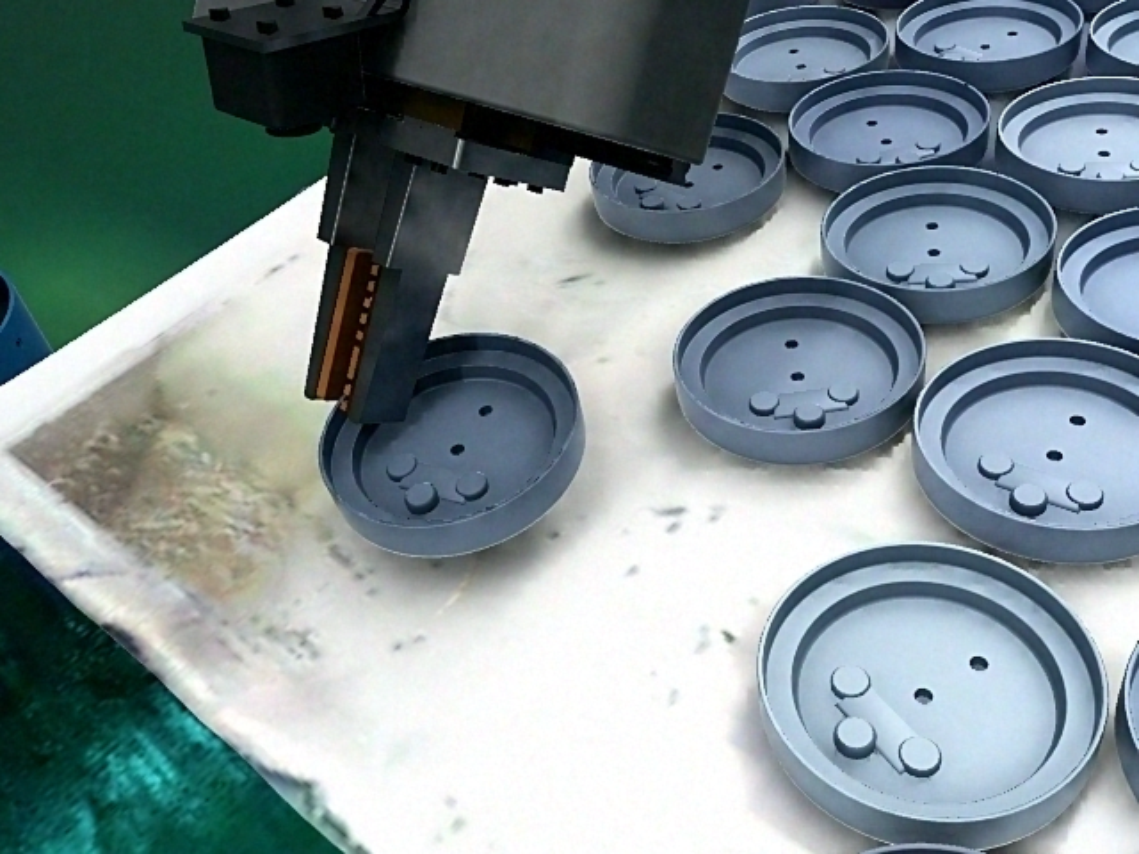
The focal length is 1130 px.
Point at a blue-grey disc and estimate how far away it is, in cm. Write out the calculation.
Location: (928, 707)
Edges: (758, 683), (1108, 705)
Size in the image = sqrt((1108 - 758)**2 + (705 - 683)**2) = 351 px
Actual size ~ 6.4 cm
Depth = focal length * actual size / size in the image = 1130 * 6.4 / 351 = 20.6 cm
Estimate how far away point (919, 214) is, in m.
0.342
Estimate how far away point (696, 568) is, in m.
0.261
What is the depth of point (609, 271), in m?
0.355
